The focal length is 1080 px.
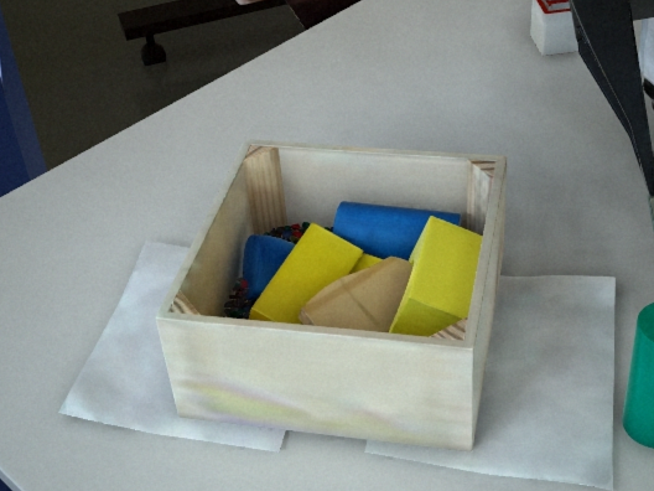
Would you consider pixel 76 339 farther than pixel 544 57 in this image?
No

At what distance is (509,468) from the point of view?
0.452m

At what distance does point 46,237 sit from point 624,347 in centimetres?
31.3

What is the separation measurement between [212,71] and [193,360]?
5.653 ft

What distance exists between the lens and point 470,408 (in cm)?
44.3

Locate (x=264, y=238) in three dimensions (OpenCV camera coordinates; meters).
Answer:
(-0.031, -0.003, 0.537)

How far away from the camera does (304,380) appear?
45.3 cm

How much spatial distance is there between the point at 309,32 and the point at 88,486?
0.395 meters

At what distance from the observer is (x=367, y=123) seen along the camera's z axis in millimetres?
663

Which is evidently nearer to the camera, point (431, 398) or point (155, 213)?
point (431, 398)

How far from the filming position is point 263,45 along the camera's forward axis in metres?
2.195

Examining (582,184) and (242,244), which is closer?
(242,244)

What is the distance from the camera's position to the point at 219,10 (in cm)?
211.1

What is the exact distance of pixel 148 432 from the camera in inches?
18.99

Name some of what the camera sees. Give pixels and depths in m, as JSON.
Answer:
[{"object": "napkin", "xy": [533, 408], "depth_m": 0.476}, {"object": "wooden box", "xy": [394, 398], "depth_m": 0.449}]

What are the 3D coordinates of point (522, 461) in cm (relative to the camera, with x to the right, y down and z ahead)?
(8.2, 9.1, 45.4)

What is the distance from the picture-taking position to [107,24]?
7.558ft

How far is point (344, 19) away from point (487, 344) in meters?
0.347
